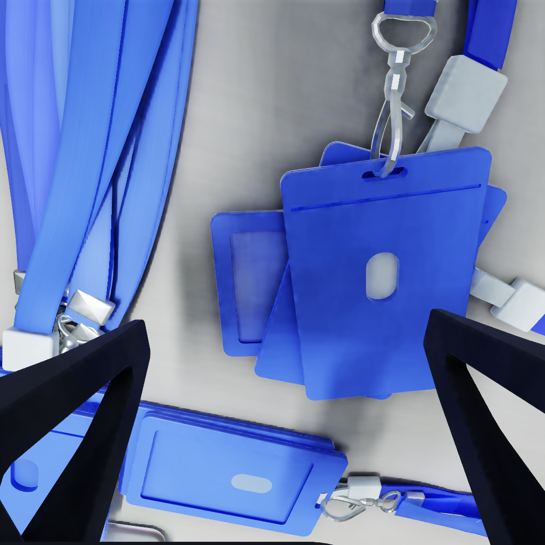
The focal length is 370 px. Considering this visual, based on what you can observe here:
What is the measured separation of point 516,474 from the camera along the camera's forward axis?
0.086 m

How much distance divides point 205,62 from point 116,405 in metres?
0.115

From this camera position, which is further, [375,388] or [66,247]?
[375,388]

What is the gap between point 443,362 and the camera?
0.105 meters

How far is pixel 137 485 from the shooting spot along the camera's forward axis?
204 mm

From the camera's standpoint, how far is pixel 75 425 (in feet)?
0.530

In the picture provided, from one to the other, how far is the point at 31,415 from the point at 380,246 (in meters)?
0.113

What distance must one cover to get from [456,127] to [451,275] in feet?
0.176

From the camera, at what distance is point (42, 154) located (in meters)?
0.131

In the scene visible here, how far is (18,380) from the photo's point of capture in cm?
6.8

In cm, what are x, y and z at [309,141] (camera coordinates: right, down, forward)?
(1.4, -5.0, 14.1)

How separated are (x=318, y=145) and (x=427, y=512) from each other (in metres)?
0.207

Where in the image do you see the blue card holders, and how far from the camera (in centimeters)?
[380, 265], 14.3 centimeters

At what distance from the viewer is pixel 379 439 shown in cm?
20.4

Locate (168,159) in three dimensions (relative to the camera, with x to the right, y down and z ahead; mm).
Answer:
(-39, -42, 140)

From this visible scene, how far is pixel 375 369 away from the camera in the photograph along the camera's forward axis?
0.167 m

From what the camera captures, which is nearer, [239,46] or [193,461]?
[239,46]

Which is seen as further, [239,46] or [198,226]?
[198,226]
